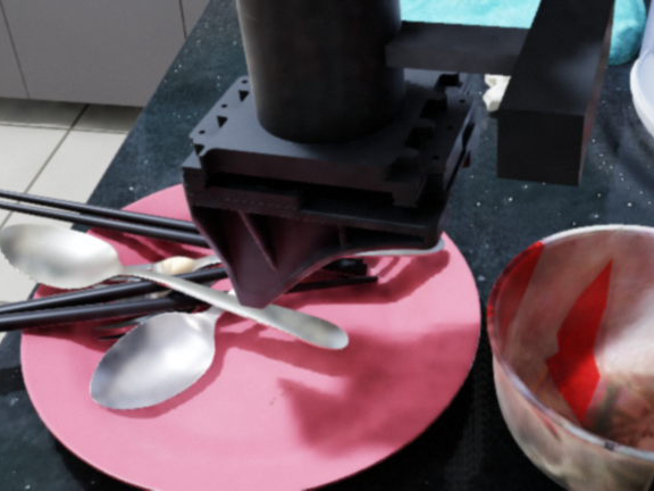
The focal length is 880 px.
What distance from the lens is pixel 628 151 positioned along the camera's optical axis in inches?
21.97

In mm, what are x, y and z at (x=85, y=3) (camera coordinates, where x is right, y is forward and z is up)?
(-520, 1907, 520)

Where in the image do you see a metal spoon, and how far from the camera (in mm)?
(63, 261), 455 mm

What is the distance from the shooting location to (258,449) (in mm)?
387

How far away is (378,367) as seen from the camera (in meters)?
0.422

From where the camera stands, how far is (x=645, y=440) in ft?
1.227

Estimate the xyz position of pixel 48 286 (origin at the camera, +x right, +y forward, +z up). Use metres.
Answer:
(-0.140, 0.445, -0.021)

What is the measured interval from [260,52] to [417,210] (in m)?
0.078

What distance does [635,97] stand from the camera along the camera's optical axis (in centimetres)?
58.3

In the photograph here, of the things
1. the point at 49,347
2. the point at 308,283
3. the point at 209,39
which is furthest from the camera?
the point at 209,39

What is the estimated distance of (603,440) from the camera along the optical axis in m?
0.302

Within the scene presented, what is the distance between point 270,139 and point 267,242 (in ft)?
0.181

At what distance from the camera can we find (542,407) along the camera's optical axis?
31.4 centimetres

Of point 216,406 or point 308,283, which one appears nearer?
point 216,406

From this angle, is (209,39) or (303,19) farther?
(209,39)

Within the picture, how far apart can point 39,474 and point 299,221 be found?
0.539ft

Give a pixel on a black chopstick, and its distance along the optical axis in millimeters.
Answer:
(13,207), 475 millimeters

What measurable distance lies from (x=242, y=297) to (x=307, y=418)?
6.3cm

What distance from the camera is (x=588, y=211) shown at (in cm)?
51.3
